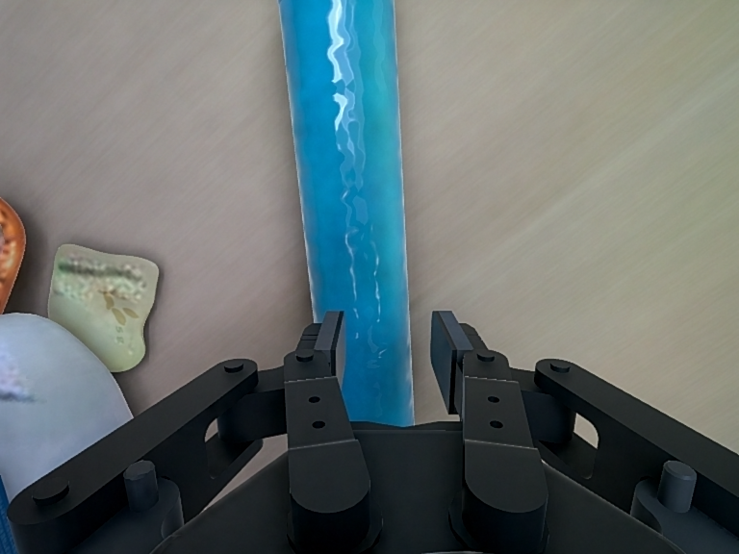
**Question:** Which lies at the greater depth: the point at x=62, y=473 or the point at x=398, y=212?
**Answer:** the point at x=398, y=212

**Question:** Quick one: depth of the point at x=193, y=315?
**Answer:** approx. 23.0 cm

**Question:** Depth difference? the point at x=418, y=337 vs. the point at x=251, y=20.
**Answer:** approx. 4.1 cm

